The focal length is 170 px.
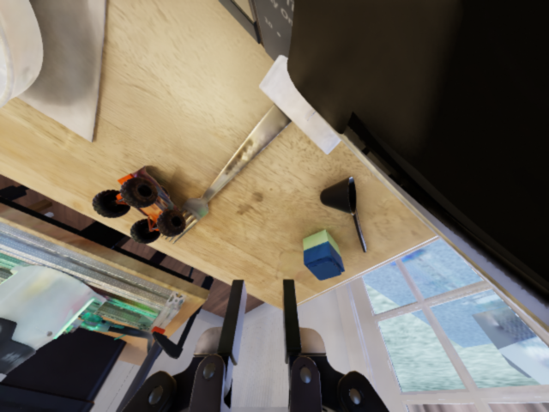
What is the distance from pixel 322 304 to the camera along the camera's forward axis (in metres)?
1.477

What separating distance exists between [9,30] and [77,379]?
108.1 cm

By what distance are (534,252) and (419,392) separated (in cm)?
132.8

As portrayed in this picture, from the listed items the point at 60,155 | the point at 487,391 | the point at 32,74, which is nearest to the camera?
the point at 32,74

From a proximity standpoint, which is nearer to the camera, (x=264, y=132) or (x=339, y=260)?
(x=264, y=132)

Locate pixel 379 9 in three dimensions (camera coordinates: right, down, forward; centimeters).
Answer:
(0.8, -1.5, 1.3)

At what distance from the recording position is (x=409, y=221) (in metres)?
0.183

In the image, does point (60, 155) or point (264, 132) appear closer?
point (264, 132)

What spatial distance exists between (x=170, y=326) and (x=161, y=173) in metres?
0.669

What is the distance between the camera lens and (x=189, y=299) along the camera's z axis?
45.8 cm

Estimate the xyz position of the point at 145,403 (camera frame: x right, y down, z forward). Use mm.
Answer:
(-48, 74, 63)

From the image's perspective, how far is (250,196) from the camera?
188 mm

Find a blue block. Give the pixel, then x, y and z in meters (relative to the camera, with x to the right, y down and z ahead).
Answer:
(323,258), at (0.051, 0.055, 0.175)

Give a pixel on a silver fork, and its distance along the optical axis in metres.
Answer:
(250,149), 0.153 metres

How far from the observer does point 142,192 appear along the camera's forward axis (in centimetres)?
15.6

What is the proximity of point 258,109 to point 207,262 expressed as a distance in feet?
0.767

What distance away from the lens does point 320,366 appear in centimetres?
7.5

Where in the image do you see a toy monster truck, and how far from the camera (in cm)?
[147,203], 15.2 cm

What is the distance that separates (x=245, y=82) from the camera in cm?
12.9

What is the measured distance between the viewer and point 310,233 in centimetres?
20.9
